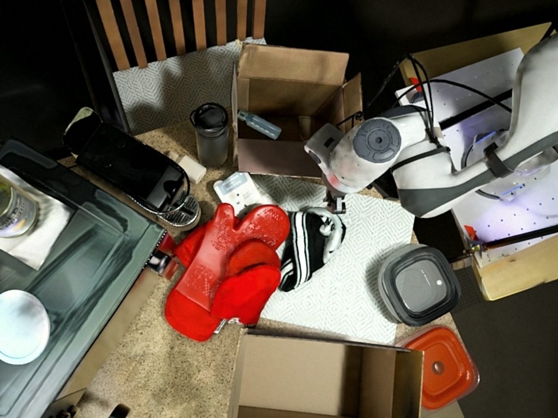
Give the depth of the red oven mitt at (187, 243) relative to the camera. 4 feet
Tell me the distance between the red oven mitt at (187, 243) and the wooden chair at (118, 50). 2 feet
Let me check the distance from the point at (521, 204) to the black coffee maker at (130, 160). 3 feet
